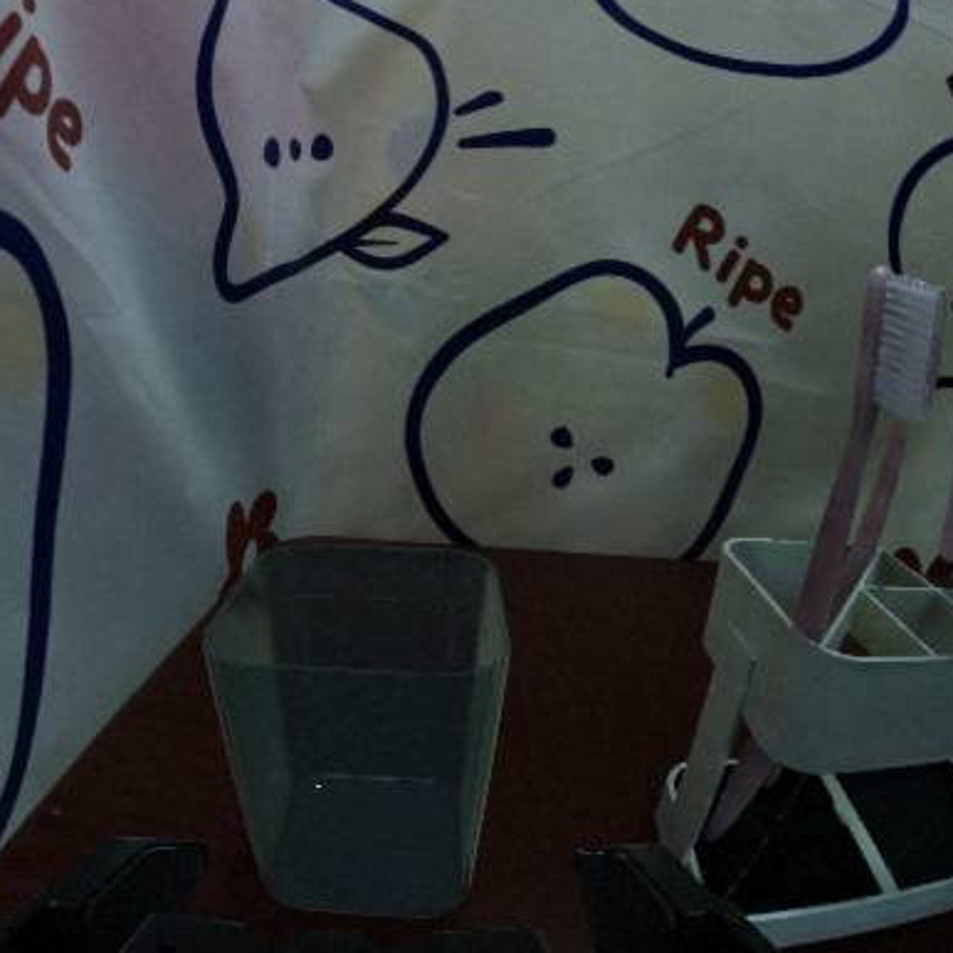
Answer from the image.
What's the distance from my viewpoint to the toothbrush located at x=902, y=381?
Looks like 8 centimetres.
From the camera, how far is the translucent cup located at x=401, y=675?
13 centimetres, roughly.
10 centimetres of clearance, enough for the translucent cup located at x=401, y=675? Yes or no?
yes
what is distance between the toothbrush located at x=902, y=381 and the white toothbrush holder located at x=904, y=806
About 20 centimetres.
